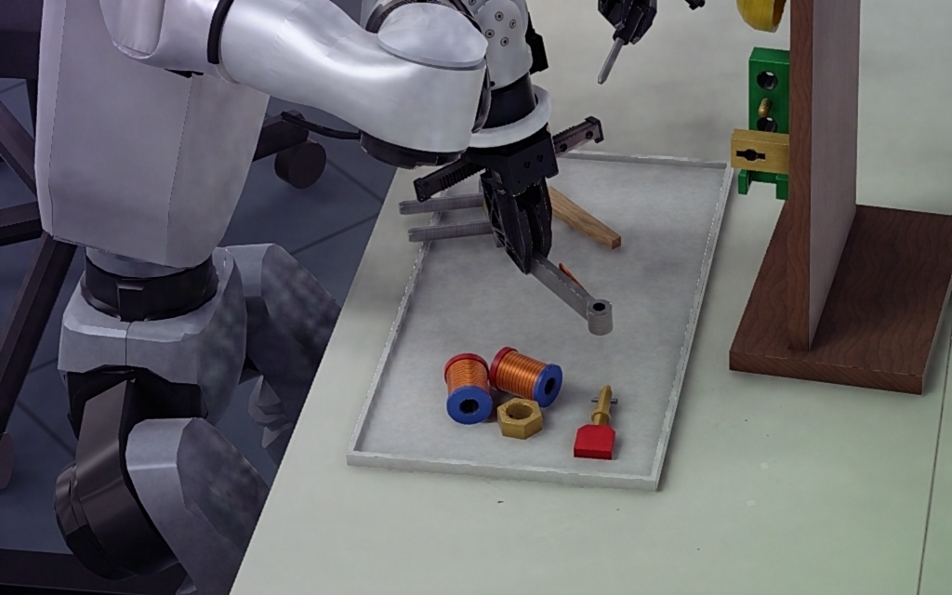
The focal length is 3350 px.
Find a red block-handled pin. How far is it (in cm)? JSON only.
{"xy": [597, 442], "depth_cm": 209.0}
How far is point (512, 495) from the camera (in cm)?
207.2
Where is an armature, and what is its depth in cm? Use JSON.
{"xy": [594, 312], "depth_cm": 209.6}
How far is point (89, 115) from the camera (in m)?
2.11
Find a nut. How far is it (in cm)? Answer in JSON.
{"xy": [535, 420], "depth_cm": 210.7}
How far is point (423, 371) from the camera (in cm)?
217.2
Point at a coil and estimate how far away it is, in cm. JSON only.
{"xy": [466, 406], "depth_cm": 212.4}
